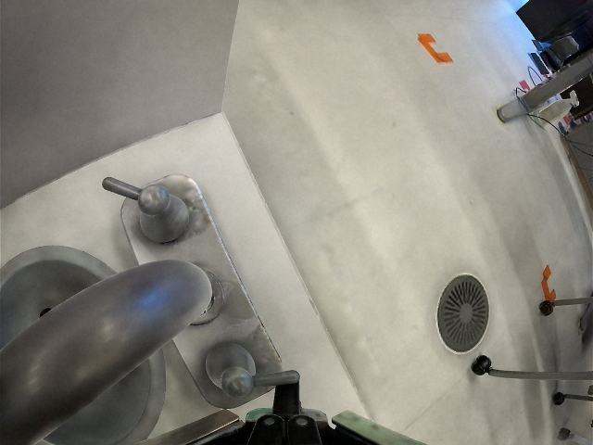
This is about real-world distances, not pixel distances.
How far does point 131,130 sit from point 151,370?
165mm

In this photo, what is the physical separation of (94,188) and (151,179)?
0.149 feet

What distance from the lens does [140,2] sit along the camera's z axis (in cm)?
9.9

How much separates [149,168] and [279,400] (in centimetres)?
17.6

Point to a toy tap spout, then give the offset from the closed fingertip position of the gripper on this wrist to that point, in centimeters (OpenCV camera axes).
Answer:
[145, 302], offset (-2.5, -7.8, -9.9)

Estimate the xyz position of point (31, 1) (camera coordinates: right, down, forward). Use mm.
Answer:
(-101, -84, 63)

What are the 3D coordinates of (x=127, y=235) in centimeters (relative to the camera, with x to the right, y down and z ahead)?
(-10.6, 0.8, 17.4)

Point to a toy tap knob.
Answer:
[236,362]

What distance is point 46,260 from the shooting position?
0.550 ft

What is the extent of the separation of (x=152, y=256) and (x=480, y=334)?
0.929 meters

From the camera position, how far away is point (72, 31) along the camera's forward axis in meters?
0.091

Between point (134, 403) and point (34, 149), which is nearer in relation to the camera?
point (34, 149)

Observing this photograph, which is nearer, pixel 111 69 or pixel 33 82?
pixel 33 82

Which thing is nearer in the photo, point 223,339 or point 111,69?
point 111,69

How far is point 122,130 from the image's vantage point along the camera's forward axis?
183 millimetres

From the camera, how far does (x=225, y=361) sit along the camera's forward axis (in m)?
0.149

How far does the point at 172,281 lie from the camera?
63mm

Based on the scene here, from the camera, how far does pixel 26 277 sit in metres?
0.172

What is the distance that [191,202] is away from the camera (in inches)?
7.45
